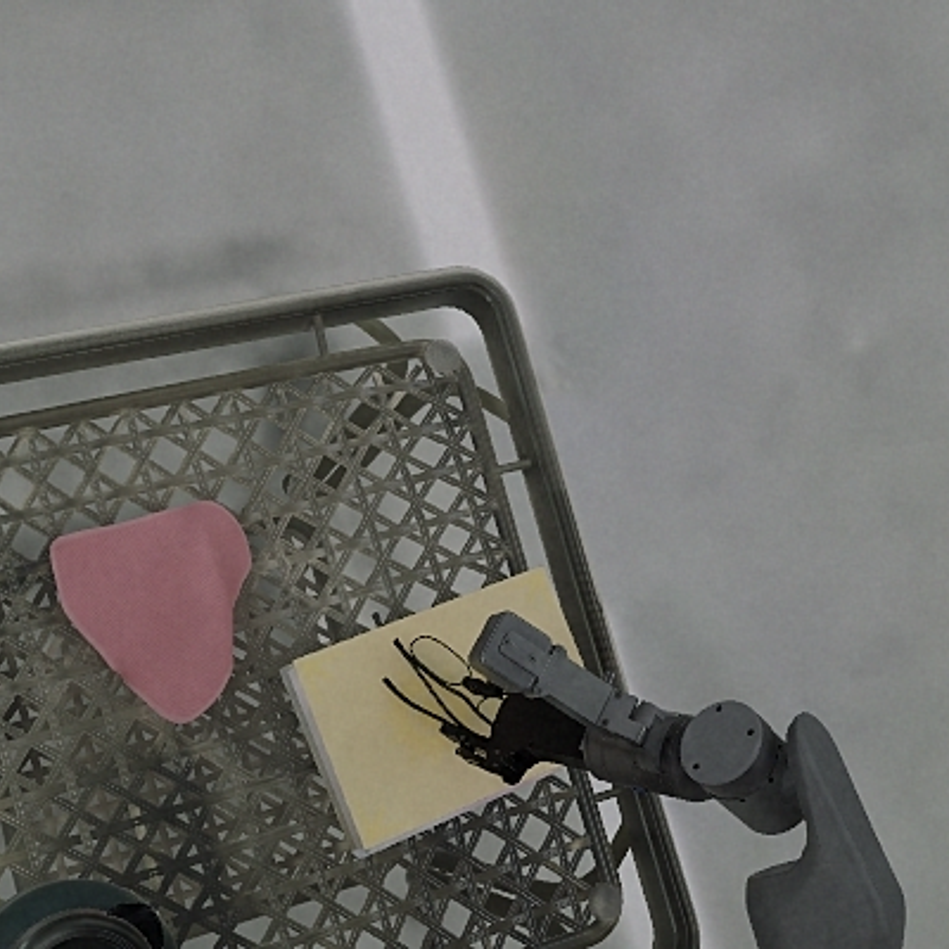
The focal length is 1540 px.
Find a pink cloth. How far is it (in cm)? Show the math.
Pixel: (186, 577)
Edge pixels: (140, 517), (191, 720)
Apparent size = √((191 - 140)² + (720 - 517)²) = 209 px
Real size ≈ 16.3 cm
Distance = focal length × real size / apparent size = 1540 × 16.3 / 209 = 120.1 cm
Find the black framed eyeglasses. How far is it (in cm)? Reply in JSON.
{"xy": [425, 658], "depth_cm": 119.6}
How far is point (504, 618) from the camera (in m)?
1.021
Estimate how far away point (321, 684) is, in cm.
119.5
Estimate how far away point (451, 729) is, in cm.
118.3
